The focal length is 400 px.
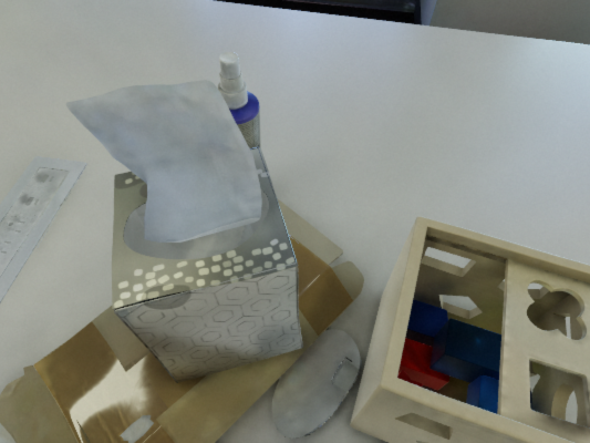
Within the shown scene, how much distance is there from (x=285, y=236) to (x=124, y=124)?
0.11 m

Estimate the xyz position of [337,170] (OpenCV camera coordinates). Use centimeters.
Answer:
(5.6, -6.9, 54.0)

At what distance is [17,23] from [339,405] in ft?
2.79

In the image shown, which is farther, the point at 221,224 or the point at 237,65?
the point at 237,65

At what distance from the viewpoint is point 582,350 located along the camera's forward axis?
270 mm

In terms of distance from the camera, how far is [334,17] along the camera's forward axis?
0.78 m

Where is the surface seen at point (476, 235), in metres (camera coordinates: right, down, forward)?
(0.138, 0.011, 0.309)

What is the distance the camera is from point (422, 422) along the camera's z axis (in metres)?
0.28

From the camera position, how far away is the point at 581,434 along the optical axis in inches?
9.46

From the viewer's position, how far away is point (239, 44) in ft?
2.34

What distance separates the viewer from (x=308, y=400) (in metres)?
0.37

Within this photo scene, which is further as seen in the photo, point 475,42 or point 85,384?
point 475,42

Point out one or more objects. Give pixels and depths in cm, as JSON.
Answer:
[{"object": "blue block", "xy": [463, 341], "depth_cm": 32.3}, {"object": "grey tissue box", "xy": [203, 326], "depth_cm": 26.4}]

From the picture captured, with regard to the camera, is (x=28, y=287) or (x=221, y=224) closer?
(x=221, y=224)

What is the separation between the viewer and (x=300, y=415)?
1.183 ft

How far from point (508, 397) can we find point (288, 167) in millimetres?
369

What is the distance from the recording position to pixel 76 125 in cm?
58.1

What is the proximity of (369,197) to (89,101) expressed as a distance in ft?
1.19
